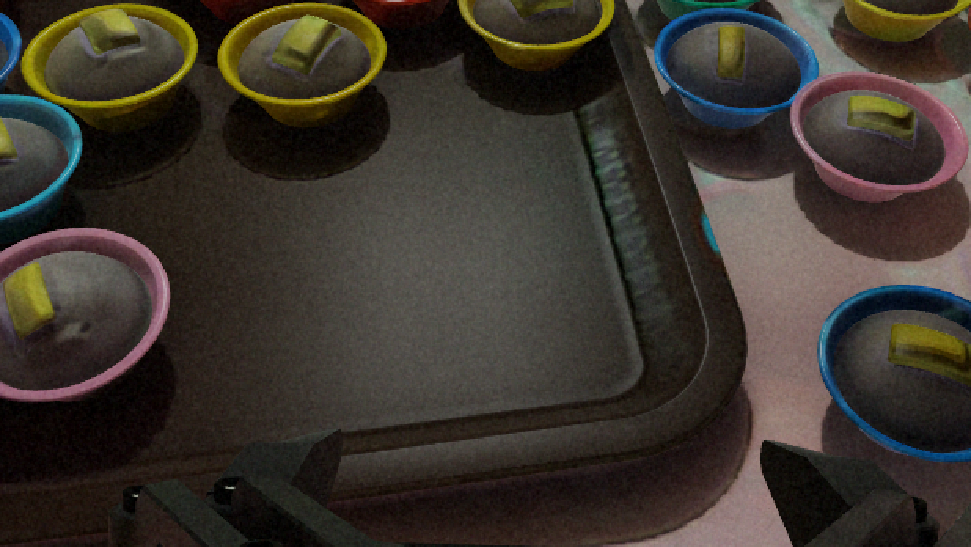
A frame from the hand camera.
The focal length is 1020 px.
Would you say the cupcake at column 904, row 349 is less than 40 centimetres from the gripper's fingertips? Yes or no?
yes
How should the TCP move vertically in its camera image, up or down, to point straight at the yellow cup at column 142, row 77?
Head up to aim at the yellow cup at column 142, row 77.
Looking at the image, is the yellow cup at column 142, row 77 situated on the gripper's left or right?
Left for the yellow cup at column 142, row 77.
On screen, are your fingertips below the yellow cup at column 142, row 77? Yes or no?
Yes.
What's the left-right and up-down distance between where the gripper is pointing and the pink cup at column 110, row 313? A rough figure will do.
That's 15 centimetres to the left and 0 centimetres up.
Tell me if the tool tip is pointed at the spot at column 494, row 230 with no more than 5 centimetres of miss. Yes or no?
yes
